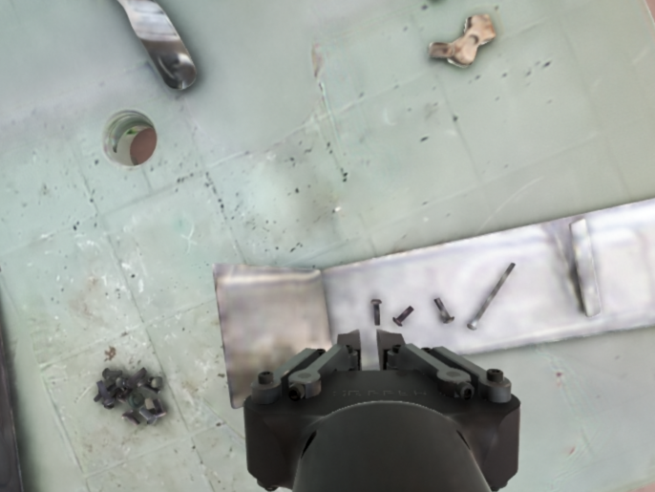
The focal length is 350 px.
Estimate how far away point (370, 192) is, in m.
0.275
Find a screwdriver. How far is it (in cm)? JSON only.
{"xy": [158, 34], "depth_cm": 25.8}
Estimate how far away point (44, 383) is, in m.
0.289
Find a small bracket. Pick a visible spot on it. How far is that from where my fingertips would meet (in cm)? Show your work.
Where the fingertips would meet: pixel (368, 333), depth ≈ 23.6 cm
Small bracket: pixel (457, 53), depth ≈ 26.7 cm
Forward = object depth − fingertip depth = 26.7 − 23.6 = 3.1 cm
Right of the fingertips ≈ 7.0 cm
Down from the fingertips ≈ -20.6 cm
Distance = √(forward² + right² + down²) = √(3.1² + 7.0² + (-20.6)²) = 22.0 cm
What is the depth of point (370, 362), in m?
0.272
